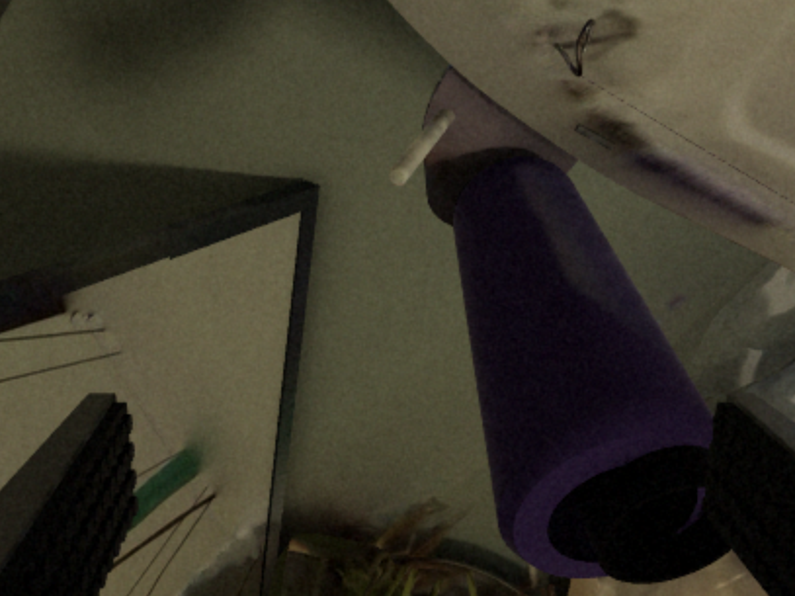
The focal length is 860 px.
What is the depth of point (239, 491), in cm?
62.9
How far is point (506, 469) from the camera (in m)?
0.19
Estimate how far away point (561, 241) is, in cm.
22.8
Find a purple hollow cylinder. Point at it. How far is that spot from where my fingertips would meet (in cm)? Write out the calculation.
Where the fingertips would meet: pixel (412, 416), depth ≈ 15.7 cm
Purple hollow cylinder: pixel (567, 507), depth ≈ 22.2 cm
Ahead = object depth - fingertip depth = 22.2 - 15.7 = 6.5 cm
Right of the fingertips ≈ 4.5 cm
Down from the fingertips ≈ 3.2 cm
Total distance = √(ahead² + right² + down²) = √(6.5² + 4.5² + 3.2²) = 8.5 cm
